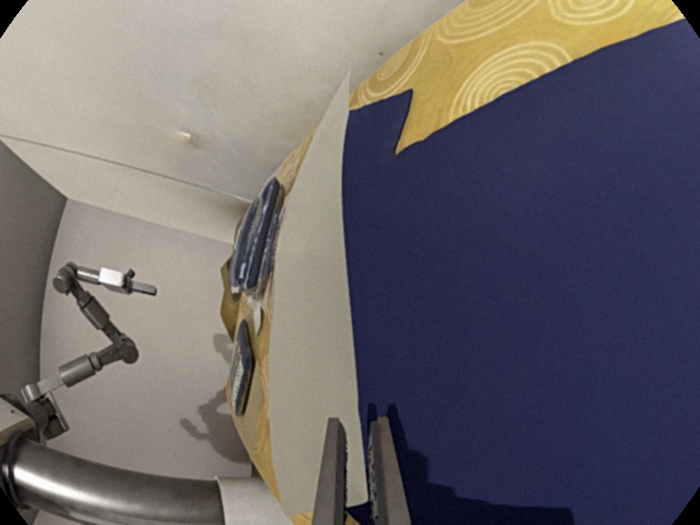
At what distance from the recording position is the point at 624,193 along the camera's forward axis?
91 mm

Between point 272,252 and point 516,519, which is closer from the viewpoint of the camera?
point 516,519

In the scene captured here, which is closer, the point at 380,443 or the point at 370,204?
the point at 380,443

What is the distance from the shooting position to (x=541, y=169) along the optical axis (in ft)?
0.45

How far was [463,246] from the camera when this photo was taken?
181 mm

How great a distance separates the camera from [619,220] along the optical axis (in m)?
0.09

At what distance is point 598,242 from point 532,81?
0.426 feet

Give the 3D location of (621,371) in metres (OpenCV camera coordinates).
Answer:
(0.119, 0.048, 0.078)

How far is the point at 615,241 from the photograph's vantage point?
3.70 inches

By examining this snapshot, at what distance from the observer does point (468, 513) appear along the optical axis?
11.3 cm

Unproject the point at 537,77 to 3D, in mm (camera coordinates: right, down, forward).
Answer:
(139, -137, 148)

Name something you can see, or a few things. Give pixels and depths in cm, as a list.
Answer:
- flat grey sheet (314,237): 13.4 cm
- bagged garment (267,205): 57.4 cm

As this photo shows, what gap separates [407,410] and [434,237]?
0.13m

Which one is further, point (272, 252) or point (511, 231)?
point (272, 252)

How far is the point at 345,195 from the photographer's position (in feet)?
1.17

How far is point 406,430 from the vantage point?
17.8 centimetres

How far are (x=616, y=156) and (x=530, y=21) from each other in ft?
0.55

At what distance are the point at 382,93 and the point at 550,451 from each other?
0.43 m
